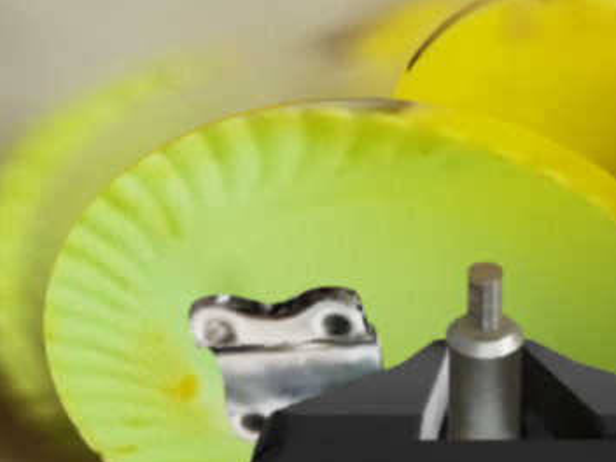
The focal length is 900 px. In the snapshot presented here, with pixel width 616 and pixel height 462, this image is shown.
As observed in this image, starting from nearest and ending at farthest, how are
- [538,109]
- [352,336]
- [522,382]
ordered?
[522,382] → [538,109] → [352,336]

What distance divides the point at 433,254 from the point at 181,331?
0.071 meters

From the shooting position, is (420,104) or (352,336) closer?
(420,104)

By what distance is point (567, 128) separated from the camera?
0.718ft

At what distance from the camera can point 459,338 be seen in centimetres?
16.9

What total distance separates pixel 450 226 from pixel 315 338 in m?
0.046

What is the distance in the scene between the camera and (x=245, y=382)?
0.262m

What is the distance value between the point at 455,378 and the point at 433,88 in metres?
0.076

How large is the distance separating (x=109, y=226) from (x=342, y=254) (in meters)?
0.057

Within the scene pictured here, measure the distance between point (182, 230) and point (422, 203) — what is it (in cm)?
5.8

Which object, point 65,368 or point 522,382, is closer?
point 522,382

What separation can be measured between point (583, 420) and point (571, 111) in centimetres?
12.1

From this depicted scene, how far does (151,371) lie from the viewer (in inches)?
10.12

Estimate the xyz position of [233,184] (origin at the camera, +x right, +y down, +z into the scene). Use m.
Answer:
(-0.017, -0.011, 0.212)

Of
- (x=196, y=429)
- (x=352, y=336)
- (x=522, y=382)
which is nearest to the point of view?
(x=522, y=382)

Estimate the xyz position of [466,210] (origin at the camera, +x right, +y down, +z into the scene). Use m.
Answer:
(0.037, -0.005, 0.210)

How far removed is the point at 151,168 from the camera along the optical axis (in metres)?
0.209

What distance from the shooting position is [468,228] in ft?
0.732

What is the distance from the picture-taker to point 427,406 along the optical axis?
117 millimetres

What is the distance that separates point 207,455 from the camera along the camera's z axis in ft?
0.905

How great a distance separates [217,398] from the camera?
269 mm

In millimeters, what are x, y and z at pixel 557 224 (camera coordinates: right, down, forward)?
(58, -1, 206)

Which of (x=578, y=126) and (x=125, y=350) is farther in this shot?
(x=125, y=350)
